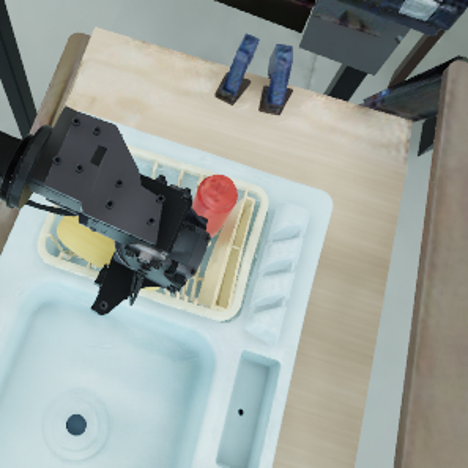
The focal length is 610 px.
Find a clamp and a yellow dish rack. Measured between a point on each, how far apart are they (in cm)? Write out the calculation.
Clamp: at (282, 59), depth ≈ 66.3 cm
Yellow dish rack: at (219, 265), depth ≈ 53.6 cm
Offset across the image ≈ 22.4 cm
Depth offset = 66.3 − 53.6 = 12.7 cm
Distance = √(offset across the image² + depth offset²) = √(22.4² + 12.7²) = 25.7 cm
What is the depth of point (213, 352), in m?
0.517
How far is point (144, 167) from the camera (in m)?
0.567
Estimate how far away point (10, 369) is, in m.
0.543
